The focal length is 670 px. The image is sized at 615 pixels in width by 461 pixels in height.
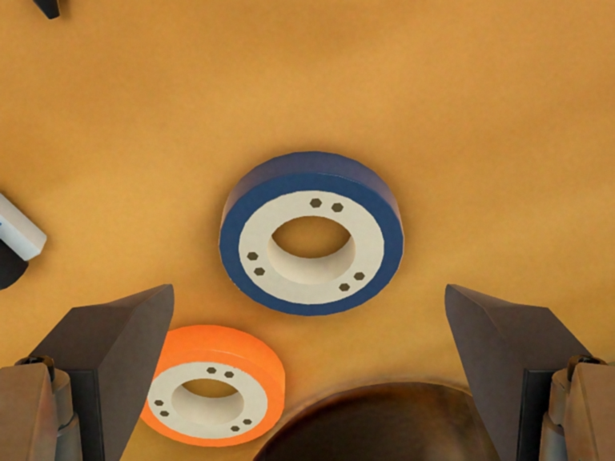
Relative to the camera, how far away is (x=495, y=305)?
0.128 meters

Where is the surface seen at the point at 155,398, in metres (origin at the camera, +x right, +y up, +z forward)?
(-0.052, -0.058, 0.229)

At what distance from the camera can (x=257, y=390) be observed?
0.744 feet

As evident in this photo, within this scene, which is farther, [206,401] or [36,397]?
[206,401]

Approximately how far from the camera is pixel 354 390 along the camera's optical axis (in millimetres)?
241

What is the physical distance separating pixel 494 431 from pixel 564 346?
0.020m

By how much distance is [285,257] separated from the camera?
203 millimetres

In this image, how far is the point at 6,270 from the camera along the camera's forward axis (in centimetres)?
19.1

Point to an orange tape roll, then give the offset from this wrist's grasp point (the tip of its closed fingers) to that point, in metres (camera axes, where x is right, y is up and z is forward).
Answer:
[208,354], offset (-0.032, -0.025, 0.054)

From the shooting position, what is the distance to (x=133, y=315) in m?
0.122

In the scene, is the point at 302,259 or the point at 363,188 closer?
the point at 363,188

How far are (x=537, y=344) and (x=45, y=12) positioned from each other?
0.128m

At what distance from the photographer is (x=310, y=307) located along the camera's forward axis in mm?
204

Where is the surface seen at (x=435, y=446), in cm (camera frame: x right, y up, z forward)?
(4.1, -7.0, 21.8)

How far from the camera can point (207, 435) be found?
9.53 inches

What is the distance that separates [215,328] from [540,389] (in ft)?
0.455

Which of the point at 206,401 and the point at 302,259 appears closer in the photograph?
the point at 302,259

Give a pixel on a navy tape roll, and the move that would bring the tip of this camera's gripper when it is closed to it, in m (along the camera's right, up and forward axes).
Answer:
(372,268), offset (0.018, 0.004, 0.031)

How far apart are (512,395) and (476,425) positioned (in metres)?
0.133
